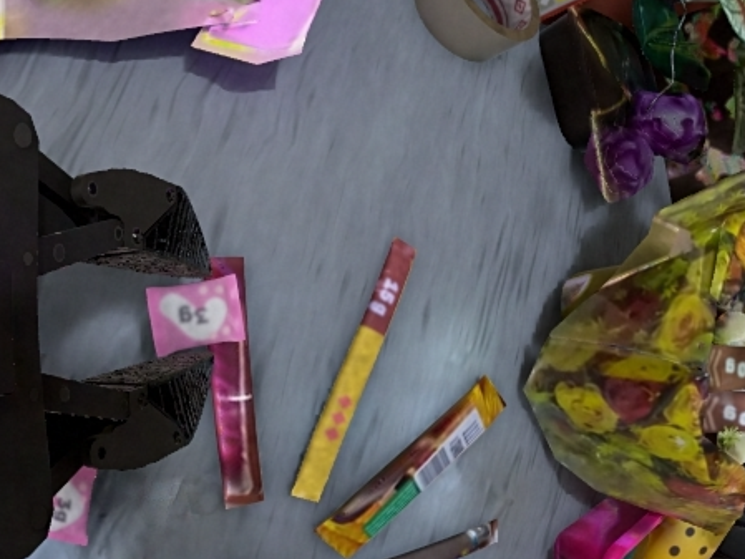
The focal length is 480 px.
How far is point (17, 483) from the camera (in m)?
0.062
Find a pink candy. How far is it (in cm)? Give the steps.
Location: (208, 306)
Endpoints: (190, 283), (200, 346)
Apparent size = sqrt((200 - 190)**2 + (346 - 283)**2) = 64 px
True size ~ 2.6 cm
Distance = focal length * true size / apparent size = 480 * 2.6 / 64 = 19.5 cm
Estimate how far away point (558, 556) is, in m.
0.397
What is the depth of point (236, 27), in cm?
20.4
